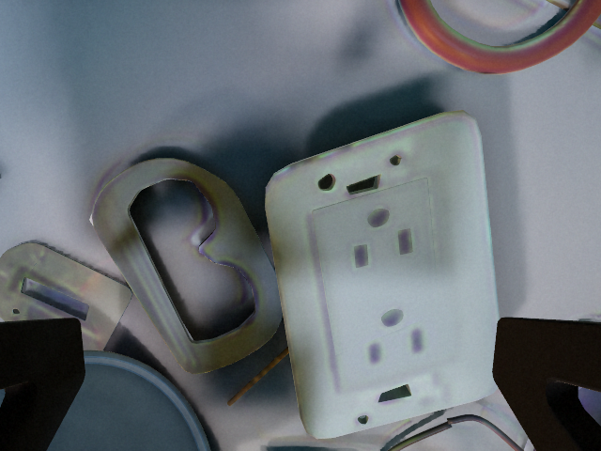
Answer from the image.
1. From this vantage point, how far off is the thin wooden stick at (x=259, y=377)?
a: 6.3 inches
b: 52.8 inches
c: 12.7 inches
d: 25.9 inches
a
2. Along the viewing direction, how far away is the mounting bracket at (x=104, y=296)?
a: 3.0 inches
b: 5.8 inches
b
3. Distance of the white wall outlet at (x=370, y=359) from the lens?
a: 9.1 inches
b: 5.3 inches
b
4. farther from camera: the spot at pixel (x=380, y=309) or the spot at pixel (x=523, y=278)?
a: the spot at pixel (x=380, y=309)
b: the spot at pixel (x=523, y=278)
b
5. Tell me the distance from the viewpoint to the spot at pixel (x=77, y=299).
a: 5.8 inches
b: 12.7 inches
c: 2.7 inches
a
